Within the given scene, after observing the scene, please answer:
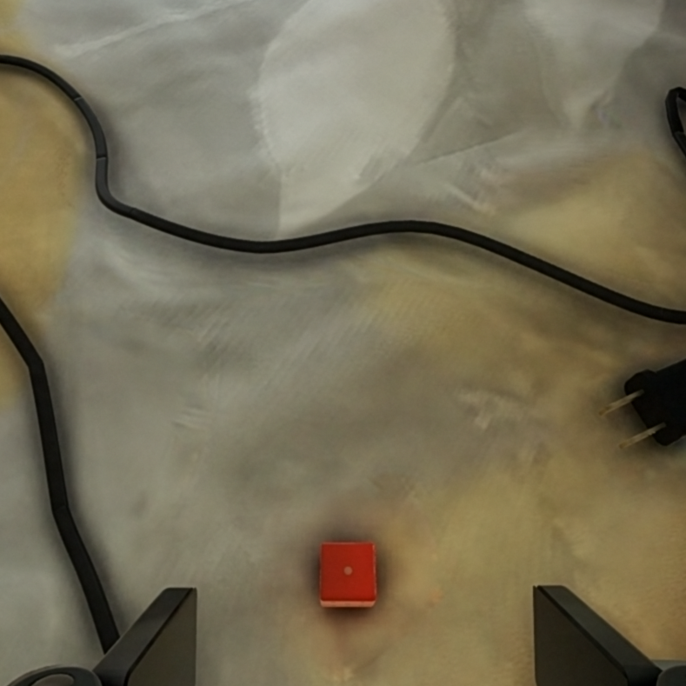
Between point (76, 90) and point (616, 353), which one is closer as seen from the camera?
point (616, 353)

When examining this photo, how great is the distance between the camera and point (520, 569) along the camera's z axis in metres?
0.169

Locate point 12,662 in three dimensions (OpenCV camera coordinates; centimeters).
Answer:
(-9.3, 9.0, 15.1)

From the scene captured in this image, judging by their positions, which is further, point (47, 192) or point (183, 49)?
point (183, 49)

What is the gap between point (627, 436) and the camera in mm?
194

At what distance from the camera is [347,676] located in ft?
0.497

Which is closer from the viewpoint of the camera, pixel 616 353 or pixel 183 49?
pixel 616 353

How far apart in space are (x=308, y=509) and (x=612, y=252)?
156mm

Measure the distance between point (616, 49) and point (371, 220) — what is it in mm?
170

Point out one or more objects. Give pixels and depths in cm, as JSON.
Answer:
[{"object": "black cord", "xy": [661, 412], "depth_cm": 18.3}]

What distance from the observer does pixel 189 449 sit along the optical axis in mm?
184

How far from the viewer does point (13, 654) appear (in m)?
0.152

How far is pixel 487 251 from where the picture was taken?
0.717ft

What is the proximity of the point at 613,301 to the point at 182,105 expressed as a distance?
212 millimetres

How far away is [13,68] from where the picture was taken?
0.907 feet

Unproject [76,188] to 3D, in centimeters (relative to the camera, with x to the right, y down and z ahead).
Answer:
(-12.0, -6.9, 24.5)

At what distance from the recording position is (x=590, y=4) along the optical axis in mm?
310

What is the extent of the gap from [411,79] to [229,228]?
0.403ft
